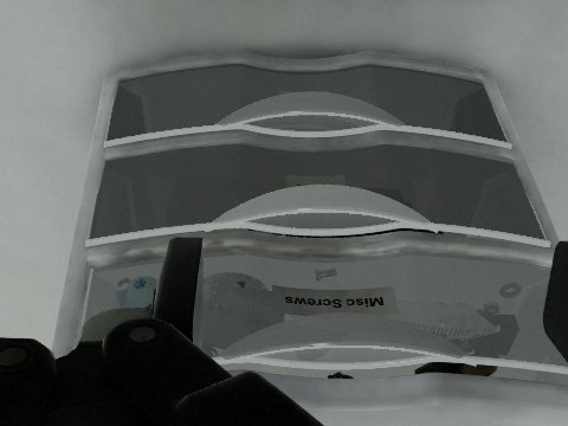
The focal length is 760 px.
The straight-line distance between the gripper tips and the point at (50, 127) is 23.8 cm.
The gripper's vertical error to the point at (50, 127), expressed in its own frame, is 2.5 cm down.
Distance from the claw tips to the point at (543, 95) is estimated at 23.0 cm.
